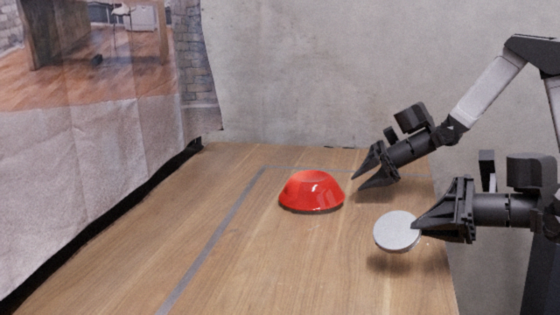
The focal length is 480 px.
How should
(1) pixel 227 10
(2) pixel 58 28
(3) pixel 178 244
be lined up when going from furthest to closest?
1. (1) pixel 227 10
2. (3) pixel 178 244
3. (2) pixel 58 28

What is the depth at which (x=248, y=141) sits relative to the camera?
66.18 inches

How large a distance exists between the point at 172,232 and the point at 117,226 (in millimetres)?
135

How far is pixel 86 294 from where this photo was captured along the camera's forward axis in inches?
32.38

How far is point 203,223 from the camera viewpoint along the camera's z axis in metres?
1.076

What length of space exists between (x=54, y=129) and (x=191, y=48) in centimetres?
64.9

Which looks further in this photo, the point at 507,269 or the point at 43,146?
the point at 507,269

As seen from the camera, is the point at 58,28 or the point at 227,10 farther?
the point at 227,10

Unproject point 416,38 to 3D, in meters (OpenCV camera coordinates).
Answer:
(0.415, -0.359, 1.445)

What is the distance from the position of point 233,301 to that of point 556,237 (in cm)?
51.0

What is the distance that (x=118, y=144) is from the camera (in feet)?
3.362

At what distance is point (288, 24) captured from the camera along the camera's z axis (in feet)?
4.995

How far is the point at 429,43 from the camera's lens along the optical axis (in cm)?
144.1

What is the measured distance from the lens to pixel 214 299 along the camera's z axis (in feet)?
2.636

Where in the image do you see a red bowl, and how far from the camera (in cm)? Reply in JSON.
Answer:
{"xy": [304, 188], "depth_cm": 111.2}

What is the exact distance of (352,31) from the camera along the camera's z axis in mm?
1482

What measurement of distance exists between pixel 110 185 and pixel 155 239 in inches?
5.74

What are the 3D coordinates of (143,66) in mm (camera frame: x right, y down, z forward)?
(-319, -211, 1111)

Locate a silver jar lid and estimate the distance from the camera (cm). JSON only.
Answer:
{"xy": [388, 241], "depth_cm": 83.4}
